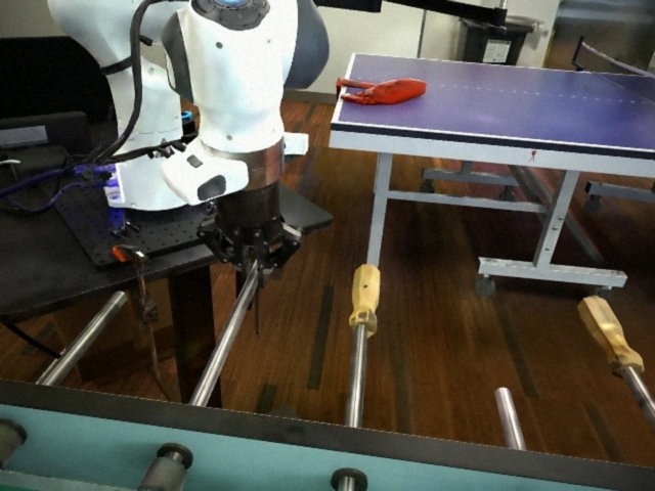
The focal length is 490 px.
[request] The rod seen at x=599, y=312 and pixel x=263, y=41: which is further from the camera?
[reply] the rod seen at x=599, y=312
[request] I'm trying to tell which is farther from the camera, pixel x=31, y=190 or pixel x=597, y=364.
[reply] pixel x=597, y=364
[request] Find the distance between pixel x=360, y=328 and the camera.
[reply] 1.9 ft
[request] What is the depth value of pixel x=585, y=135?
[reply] 5.3 ft
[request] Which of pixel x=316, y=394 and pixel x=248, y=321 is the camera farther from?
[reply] pixel x=248, y=321
